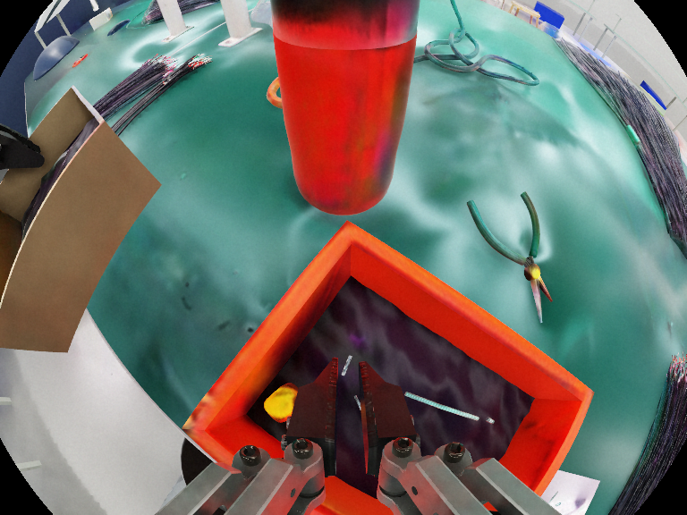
Prompt: Pixel [258, 436] is how far from the camera?
Response: 11.9 cm.

Prompt: what depth is the cardboard box at [64, 241] at
Response: 5.4 cm.

Prompt: What's the range from the camera to the white rack post at [234, 16]?
Response: 26.0 cm.

Prompt: the depth at the red heat gun at [359, 74]?
Response: 8.5 cm.

Prompt: how far between the white rack post at [234, 16] and the green-handled pliers at [533, 271]
Response: 49.0 cm.

Prompt: Can you tell how far pixel [84, 410] is from the camera?
Response: 69.7 cm.

Prompt: Compared with the green-handled pliers at [533, 271], is pixel [394, 48] closer to the camera?
Response: Yes.

Prompt: Is the gap between the camera and pixel [127, 406] smaller than 200 cm?
Response: Yes.

